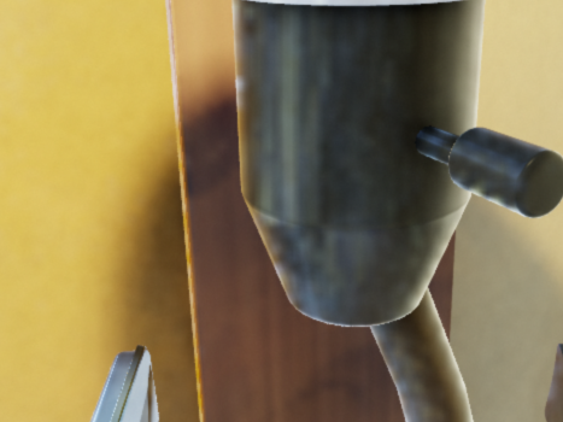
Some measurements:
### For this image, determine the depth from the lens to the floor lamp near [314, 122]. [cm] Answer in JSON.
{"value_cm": 12.2}

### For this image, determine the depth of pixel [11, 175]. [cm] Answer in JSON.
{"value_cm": 39.2}

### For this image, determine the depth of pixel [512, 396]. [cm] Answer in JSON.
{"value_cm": 63.1}

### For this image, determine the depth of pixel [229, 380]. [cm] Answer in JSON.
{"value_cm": 48.0}

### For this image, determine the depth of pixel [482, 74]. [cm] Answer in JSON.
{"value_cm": 51.3}

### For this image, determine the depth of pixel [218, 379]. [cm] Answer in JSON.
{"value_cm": 47.5}

